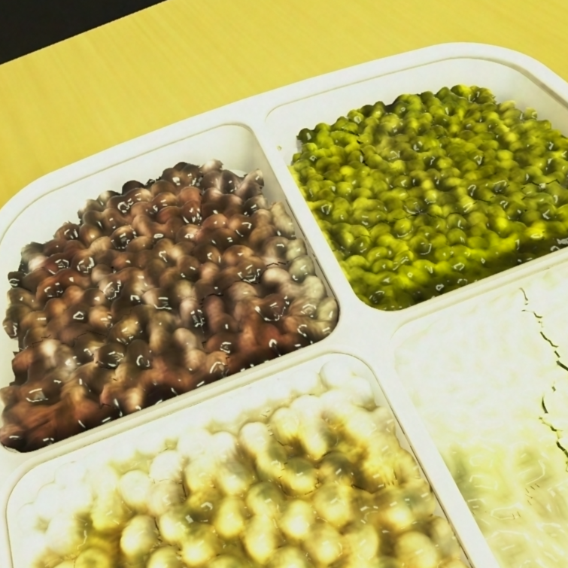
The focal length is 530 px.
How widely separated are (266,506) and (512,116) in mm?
123

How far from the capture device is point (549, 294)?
0.115 metres

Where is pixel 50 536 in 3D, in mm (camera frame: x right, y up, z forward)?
(-44, -48, 99)

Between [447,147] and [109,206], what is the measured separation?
3.68 inches

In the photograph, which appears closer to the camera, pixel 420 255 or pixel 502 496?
pixel 502 496

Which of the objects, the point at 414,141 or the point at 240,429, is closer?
the point at 240,429

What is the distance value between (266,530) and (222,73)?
0.167 m

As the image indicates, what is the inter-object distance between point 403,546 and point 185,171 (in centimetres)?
10.8

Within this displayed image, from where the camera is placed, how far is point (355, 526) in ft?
0.311

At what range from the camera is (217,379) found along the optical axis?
111 mm

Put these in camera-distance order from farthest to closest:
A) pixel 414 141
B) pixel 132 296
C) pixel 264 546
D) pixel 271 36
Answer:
pixel 271 36 > pixel 414 141 > pixel 132 296 > pixel 264 546

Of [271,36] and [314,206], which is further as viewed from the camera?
[271,36]

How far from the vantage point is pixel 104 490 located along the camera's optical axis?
0.103 meters

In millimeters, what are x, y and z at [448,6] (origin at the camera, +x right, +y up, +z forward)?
(65, 110, 217)

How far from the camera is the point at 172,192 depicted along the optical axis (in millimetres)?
148

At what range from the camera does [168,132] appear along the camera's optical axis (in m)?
0.148

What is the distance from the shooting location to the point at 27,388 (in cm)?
11.3

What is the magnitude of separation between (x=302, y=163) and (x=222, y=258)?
0.128 ft

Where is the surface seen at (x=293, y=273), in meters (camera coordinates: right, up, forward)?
(0.002, 0.002, 0.125)

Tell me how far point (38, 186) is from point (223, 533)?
0.100m

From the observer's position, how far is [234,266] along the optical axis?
0.418 ft

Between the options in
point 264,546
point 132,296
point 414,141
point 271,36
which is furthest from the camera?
point 271,36

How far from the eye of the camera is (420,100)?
161 millimetres
